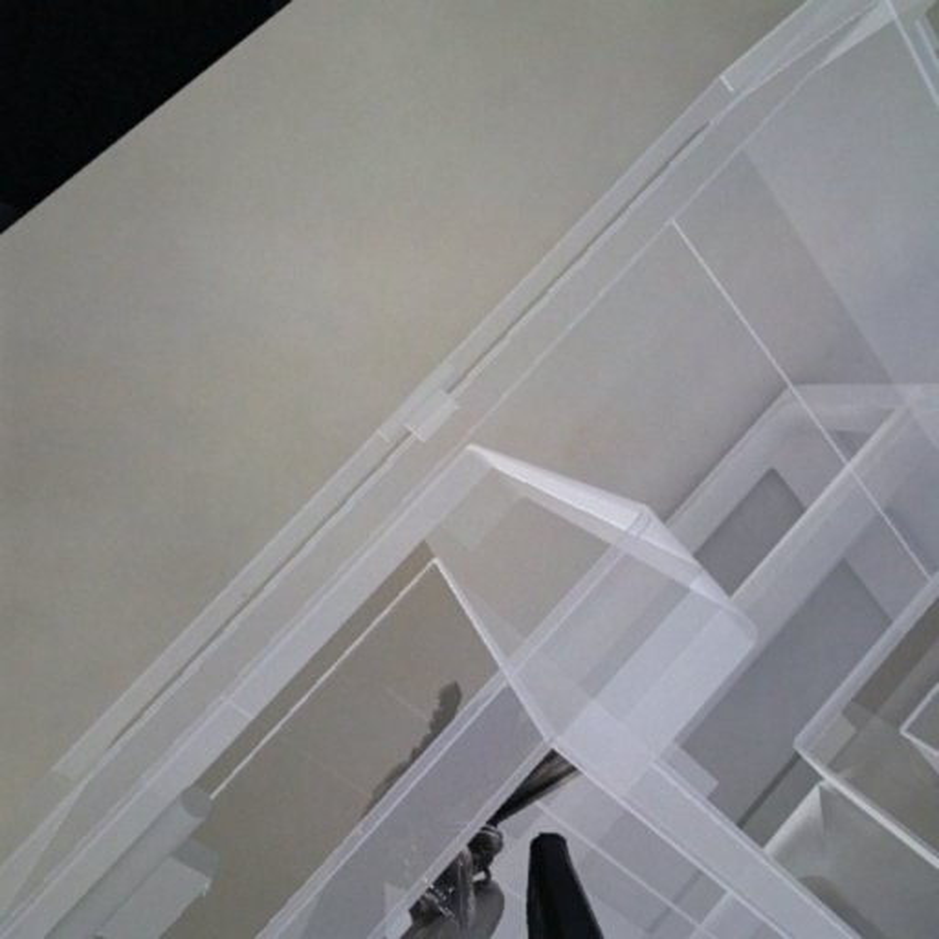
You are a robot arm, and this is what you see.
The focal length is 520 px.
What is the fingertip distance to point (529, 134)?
approximately 11.3 inches

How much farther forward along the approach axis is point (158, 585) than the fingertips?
approximately 5.7 inches

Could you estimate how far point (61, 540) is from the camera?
approximately 9.0 inches

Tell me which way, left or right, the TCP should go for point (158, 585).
left

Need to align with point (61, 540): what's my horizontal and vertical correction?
left 6.9 inches / up 0.4 inches

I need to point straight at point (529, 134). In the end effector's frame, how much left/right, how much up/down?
right 1.2 inches / up 7.5 inches

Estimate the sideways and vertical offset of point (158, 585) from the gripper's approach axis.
left 5.5 inches / down 0.6 inches

